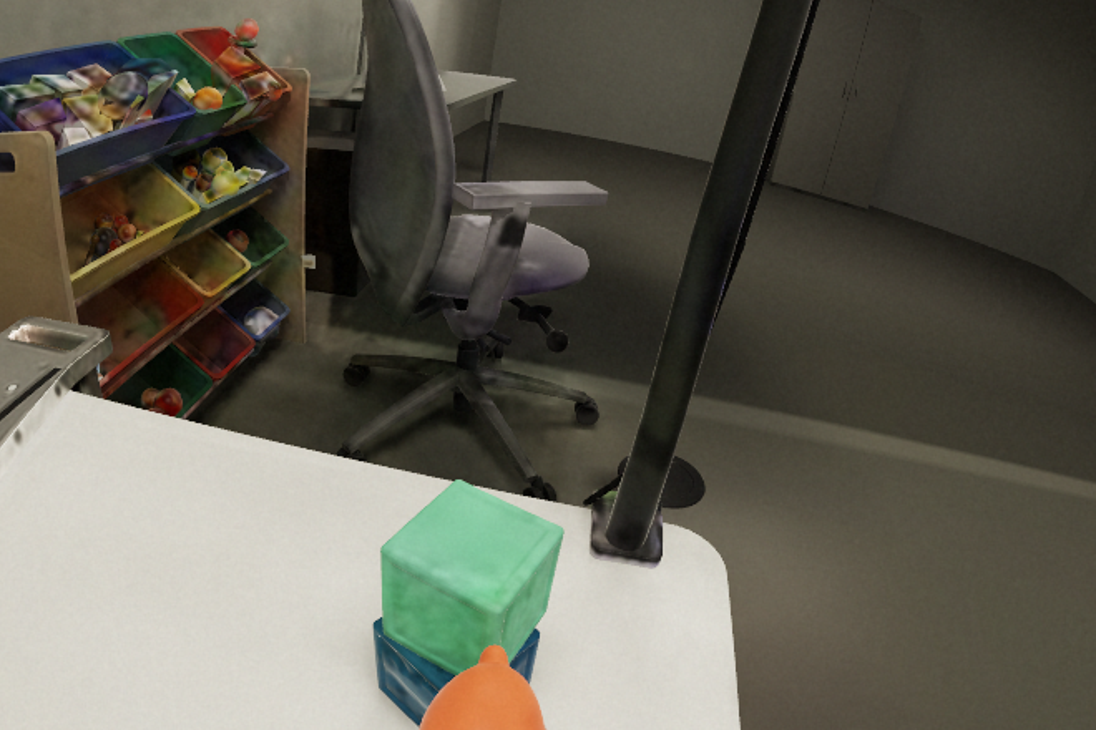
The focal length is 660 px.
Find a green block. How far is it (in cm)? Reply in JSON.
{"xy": [480, 579], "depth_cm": 23.6}
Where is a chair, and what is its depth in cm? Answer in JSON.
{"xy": [409, 158], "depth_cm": 107.3}
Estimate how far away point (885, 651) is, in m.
1.159
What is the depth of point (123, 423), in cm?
42.2
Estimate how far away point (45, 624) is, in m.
0.272
